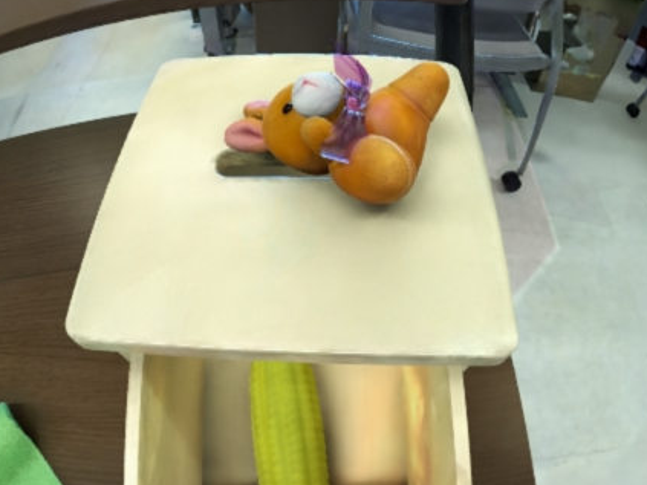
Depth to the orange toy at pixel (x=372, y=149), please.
Roughly 12.0 cm from the viewpoint.
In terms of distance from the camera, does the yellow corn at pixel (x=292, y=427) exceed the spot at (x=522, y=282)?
no
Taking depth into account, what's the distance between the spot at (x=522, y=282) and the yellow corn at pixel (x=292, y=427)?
That's roughly 105.3 cm.
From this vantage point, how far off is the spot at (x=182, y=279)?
Depth: 13.9 cm.
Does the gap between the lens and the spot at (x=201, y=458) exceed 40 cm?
no
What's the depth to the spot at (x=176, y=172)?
Its depth is about 16.4 cm.
